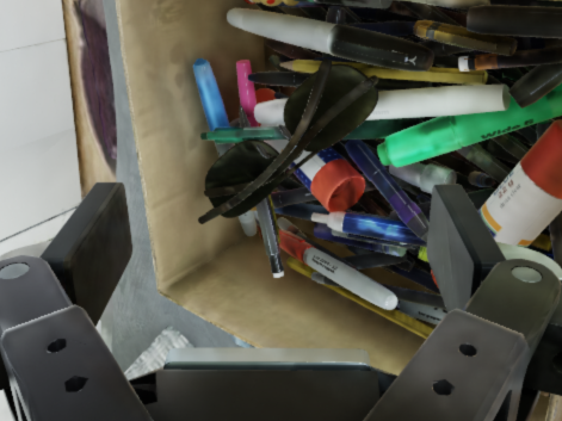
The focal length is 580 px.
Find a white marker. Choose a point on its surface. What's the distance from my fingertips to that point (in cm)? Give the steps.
Where the fingertips would meet: pixel (279, 200), depth ≈ 16.1 cm
White marker: pixel (418, 105), depth ≈ 27.6 cm
Ahead = object depth - fingertip depth = 27.6 - 16.1 = 11.5 cm
Right of the fingertips ≈ 6.2 cm
Down from the fingertips ≈ -3.5 cm
Distance = √(ahead² + right² + down²) = √(11.5² + 6.2² + (-3.5)²) = 13.5 cm
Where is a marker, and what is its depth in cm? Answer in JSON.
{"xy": [276, 26], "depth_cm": 31.6}
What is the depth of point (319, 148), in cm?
31.5
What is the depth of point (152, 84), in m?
0.324
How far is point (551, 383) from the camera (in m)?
0.105
